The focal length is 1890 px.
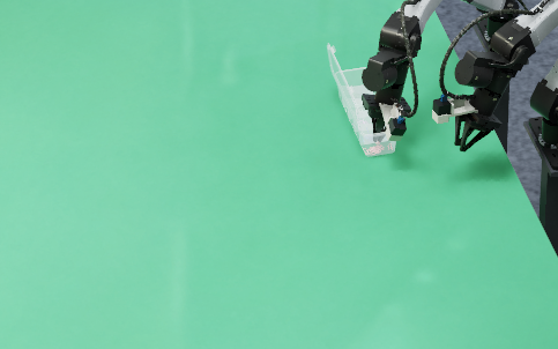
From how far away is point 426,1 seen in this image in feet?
13.619

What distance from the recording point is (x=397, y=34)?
410.0cm

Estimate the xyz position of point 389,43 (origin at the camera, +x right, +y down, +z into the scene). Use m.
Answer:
(0.241, -0.285, 4.115)

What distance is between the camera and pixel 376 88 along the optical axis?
4081 mm

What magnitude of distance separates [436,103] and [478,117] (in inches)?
3.79

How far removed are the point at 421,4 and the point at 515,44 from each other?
28.0 centimetres

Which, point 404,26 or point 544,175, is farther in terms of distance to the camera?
point 544,175

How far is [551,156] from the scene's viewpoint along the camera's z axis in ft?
13.713

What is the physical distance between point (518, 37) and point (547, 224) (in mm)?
554

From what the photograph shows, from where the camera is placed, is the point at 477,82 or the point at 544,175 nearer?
the point at 477,82

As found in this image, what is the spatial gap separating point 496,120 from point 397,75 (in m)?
0.247

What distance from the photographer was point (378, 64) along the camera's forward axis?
159.89 inches

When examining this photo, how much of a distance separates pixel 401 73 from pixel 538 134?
0.363 m

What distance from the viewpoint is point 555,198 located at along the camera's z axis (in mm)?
4296

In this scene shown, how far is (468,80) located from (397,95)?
0.247 meters

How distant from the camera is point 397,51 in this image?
13.561ft

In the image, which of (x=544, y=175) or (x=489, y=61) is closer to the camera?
(x=489, y=61)

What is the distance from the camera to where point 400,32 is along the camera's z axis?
4.099 metres

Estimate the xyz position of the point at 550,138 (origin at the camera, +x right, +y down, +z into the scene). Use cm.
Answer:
(60.2, -8.1, 419.5)

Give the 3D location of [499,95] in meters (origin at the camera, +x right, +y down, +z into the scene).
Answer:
(0.470, -0.169, 4.033)

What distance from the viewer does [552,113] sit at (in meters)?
4.132
